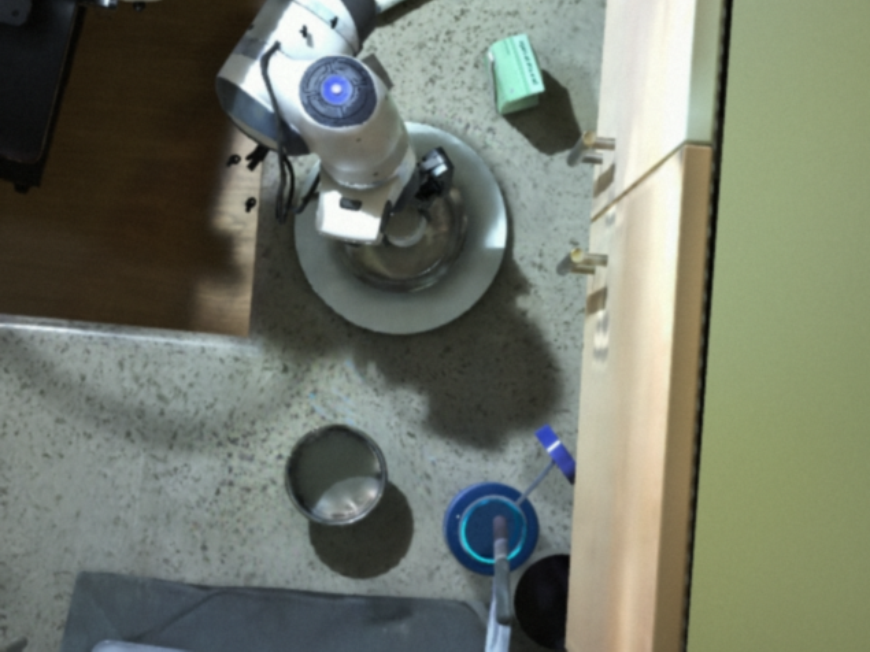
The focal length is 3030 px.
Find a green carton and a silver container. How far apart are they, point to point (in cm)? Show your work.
Green carton: pixel (514, 93), depth ≈ 309.6 cm
Silver container: pixel (337, 496), depth ≈ 318.0 cm
Offset in the image plane ≈ 45.6 cm
Depth offset = 318.0 - 309.6 = 8.4 cm
Straight-line distance = √(offset in the image plane² + depth offset²) = √(45.6² + 8.4²) = 46.4 cm
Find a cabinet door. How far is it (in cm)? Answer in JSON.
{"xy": [630, 559], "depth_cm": 201.9}
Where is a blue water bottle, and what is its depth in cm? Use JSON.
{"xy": [478, 510], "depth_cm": 318.7}
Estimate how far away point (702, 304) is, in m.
1.843
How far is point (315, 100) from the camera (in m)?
2.745
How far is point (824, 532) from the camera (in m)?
1.839
